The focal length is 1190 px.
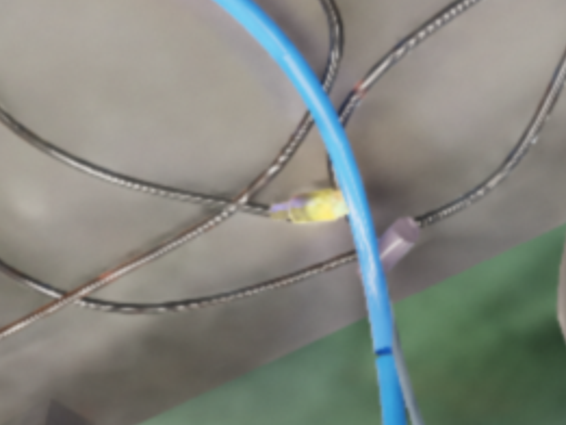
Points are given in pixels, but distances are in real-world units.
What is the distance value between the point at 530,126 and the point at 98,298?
0.567ft

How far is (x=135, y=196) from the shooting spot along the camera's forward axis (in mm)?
391

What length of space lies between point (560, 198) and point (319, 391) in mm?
139

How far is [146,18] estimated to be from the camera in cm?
33.4

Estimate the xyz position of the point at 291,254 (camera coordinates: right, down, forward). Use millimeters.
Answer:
(3, 14, 407)

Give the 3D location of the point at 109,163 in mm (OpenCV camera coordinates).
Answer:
(-56, -16, 381)

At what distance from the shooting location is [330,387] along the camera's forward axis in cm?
46.6

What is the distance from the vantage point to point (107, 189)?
1.280 ft

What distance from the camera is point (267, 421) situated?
0.49 m

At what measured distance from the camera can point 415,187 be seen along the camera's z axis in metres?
0.38

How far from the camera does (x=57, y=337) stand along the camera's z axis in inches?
17.96

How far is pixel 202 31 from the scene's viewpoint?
13.22 inches

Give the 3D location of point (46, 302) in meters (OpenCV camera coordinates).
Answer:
(-0.087, 0.033, 0.440)

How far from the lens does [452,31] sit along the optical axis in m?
0.33
